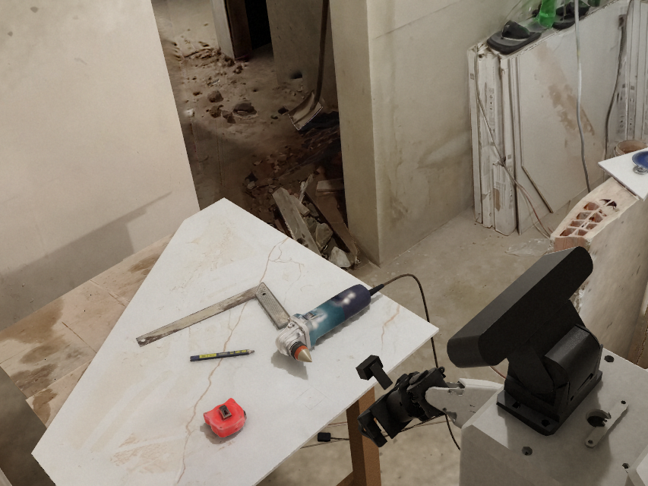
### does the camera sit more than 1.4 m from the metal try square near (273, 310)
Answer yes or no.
yes

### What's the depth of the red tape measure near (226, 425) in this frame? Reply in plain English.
I'd estimate 1.50 m.

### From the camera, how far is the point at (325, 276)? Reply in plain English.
Close to 1.89 m.

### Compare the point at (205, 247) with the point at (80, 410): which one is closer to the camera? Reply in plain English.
The point at (80, 410) is nearer the lens.

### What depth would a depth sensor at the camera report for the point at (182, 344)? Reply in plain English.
About 1.74 m.

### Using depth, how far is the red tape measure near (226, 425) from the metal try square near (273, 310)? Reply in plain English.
Just about 0.37 m.

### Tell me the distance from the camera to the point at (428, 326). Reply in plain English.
It's 1.71 m away.

